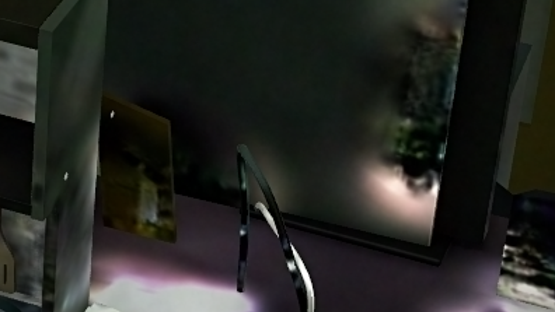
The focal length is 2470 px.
[request] So how far away from us is the point at x=222, y=150 in this picture (m)? A rough figure will do. Return JSON.
[reply] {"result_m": 2.6}
[request] How far is the point at x=275, y=227 to the point at x=321, y=301 (m)? A rough figure will do. Return JSON.
[reply] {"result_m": 0.2}
[request] How far is the point at x=321, y=301 from where the picture was taken (m)? A rough figure will do. Return JSON.
[reply] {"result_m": 2.5}
[request] Give me the depth of the point at x=2, y=311. (Unit: m) A rough figure will do. Return JSON.
[reply] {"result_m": 2.3}
[request] What's the distance from my viewpoint to the point at x=285, y=97 (m)? A rough figure will do. Return JSON.
[reply] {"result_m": 2.5}
